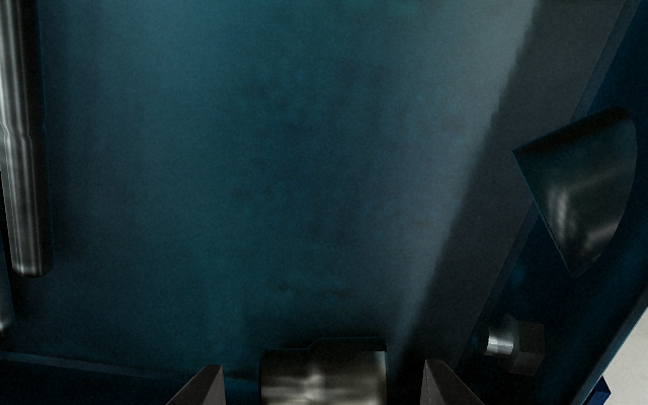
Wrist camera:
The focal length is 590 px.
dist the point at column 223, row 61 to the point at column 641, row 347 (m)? roughly 1.394m
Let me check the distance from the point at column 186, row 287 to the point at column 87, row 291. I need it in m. Around 0.020m, point to point.
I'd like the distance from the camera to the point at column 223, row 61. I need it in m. Depth: 0.092m.
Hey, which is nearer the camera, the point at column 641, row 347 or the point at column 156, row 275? The point at column 156, row 275 sits closer.
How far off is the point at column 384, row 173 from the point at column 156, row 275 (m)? That's roughly 0.050m.
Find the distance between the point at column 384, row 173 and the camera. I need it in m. It's 0.103m away.
